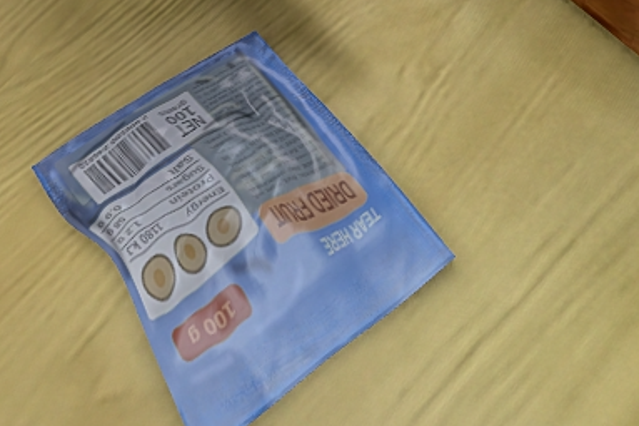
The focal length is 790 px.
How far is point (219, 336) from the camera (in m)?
0.335
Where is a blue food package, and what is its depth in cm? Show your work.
Position in the image: (286, 202)
Edges: (133, 300), (348, 131)
Size in the image = √((348 - 133)² + (300 - 131)²) = 273 px
Physical size ≈ 12.2 cm
Depth = focal length · physical size / size in the image = 790 · 12.2 / 273 = 35.3 cm
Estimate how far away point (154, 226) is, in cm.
35.1
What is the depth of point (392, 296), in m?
0.338
